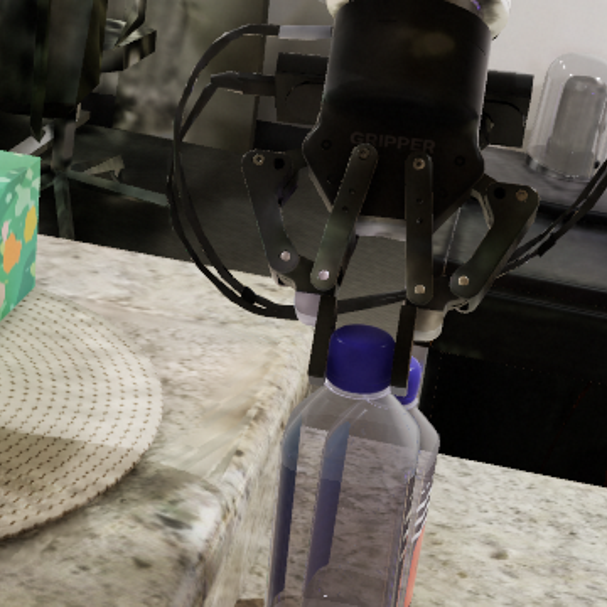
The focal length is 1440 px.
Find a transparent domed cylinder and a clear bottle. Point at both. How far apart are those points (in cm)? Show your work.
Transparent domed cylinder: pixel (562, 140), depth ≈ 203.6 cm
Clear bottle: pixel (363, 454), depth ≈ 62.4 cm
Difference across the image ≈ 48.2 cm
Depth difference = 203.6 − 62.4 = 141.2 cm
Total distance = √(difference across the image² + depth difference²) = √(48.2² + 141.2²) = 149.2 cm
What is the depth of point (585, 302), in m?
1.80
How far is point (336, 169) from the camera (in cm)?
65.0
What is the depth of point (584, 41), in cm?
210.1
